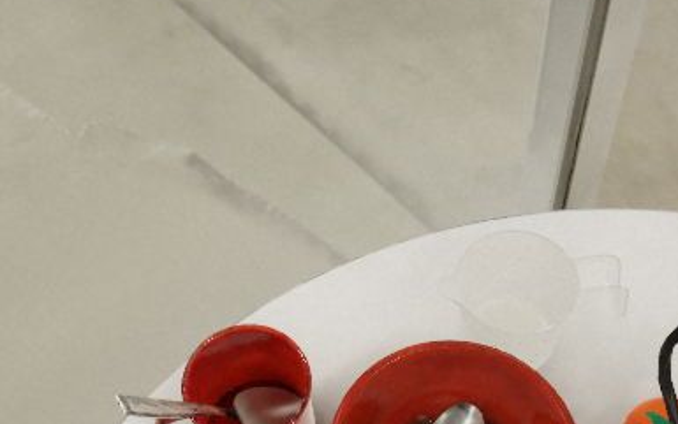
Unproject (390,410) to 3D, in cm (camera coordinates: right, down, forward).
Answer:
(3.5, 13.9, 74.9)

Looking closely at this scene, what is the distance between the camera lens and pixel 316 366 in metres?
0.793

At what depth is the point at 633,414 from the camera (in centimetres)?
72.1

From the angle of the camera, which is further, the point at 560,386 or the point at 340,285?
the point at 340,285

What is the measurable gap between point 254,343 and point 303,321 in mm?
81

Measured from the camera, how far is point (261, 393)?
763 mm

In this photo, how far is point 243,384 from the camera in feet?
2.577

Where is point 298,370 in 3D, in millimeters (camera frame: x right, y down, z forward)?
(-28, 110, 737)

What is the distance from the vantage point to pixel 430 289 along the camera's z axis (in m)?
0.823

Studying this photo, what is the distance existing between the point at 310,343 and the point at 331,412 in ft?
0.189

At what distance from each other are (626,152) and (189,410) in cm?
124.0

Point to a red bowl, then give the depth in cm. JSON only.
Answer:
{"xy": [492, 384], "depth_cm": 74.4}

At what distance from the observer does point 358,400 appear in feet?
2.369

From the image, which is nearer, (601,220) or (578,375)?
(578,375)

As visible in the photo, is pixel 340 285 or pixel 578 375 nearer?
pixel 578 375

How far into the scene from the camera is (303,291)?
0.829m

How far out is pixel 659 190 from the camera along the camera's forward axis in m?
1.722

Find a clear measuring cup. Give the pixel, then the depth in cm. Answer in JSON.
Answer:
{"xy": [513, 270], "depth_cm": 78.6}

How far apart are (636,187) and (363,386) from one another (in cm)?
111.5

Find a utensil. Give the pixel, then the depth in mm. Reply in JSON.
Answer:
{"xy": [273, 402], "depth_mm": 764}
